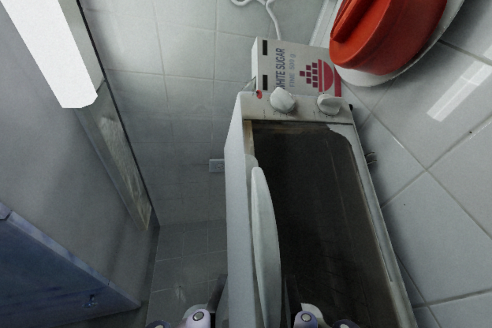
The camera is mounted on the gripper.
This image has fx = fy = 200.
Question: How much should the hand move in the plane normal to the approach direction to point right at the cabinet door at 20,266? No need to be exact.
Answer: 39 cm left, 8 cm down

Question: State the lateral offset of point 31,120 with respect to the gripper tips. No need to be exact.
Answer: 32 cm left

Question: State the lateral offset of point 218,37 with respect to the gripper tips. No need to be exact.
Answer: 10 cm left

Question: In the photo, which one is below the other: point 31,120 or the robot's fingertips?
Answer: the robot's fingertips

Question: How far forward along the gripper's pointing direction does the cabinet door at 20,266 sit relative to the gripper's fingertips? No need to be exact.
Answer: 18 cm

